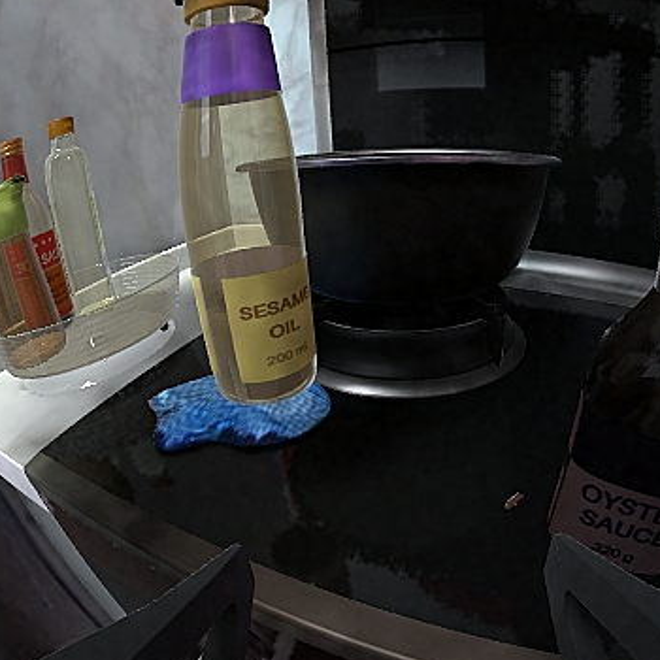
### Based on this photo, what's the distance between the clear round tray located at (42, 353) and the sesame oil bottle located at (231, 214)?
Approximately 29.2 cm.

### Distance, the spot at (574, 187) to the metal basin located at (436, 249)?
Around 32.4 cm, point to point.

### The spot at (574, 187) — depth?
Its depth is about 45.9 cm.

